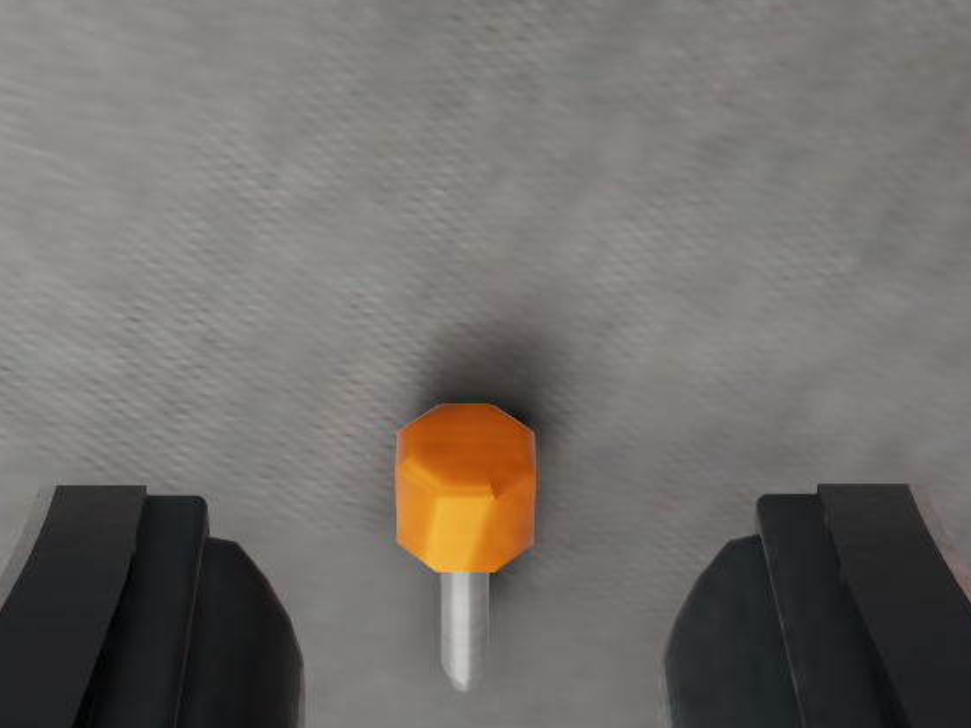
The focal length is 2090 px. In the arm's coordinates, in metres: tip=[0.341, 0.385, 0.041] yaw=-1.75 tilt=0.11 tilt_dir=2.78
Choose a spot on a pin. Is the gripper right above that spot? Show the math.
Pin: pixel (465, 479)
Going straight down, the gripper lands at: (480, 347)
Error right in the image ≈ -0.001 m
Error up in the image ≈ -0.004 m
Image right, in the arm's axes = (cos(yaw), sin(yaw)) = (cos(-1.75), sin(-1.75)) = (-0.178, -0.984)
Image up, in the arm's axes = (-sin(yaw), cos(yaw)) = (0.984, -0.178)
Move = error right × image right + error up × image up = -0.001 × (-0.178, -0.984) + (-0.004) × (0.984, -0.178) = (-0.004, 0.002) m
Goal = tip + move = (0.341, 0.385) + (-0.004, 0.002) = (0.337, 0.387) m
Distance to move = √((-0.004)² + 0.002²) = 0.004 m
Lined up (within 0.02 m)? 0.004 < 0.02, so yes
